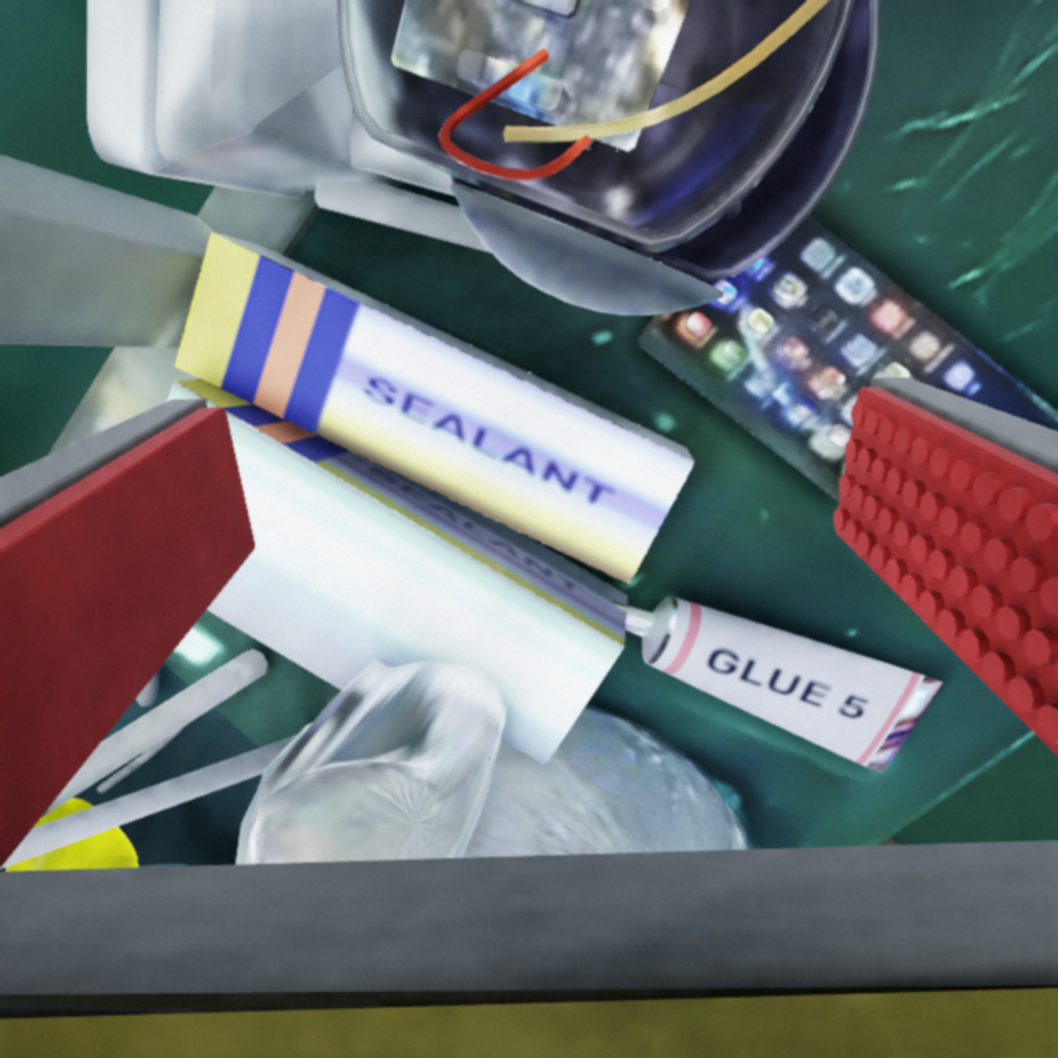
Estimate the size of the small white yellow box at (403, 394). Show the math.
True size ≈ 21.6 cm
Edge pixels: (194, 295), (664, 519)
Apparent size = √((664 - 194)² + (519 - 295)²) = 521 px
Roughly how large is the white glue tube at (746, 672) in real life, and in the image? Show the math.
True size ≈ 13.9 cm
Edge pixels: (642, 637), (913, 728)
Apparent size = √((913 - 642)² + (728 - 637)²) = 286 px
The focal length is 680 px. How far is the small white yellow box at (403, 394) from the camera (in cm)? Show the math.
Depth = focal length · true size / apparent size = 680 · 21.6 / 521 = 28.2 cm
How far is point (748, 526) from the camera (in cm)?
31.2
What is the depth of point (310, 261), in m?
0.316
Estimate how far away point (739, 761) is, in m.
0.341
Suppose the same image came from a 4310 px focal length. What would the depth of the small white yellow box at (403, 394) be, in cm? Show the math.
Depth = focal length · true size / apparent size = 4310 · 21.6 / 521 = 178.7 cm
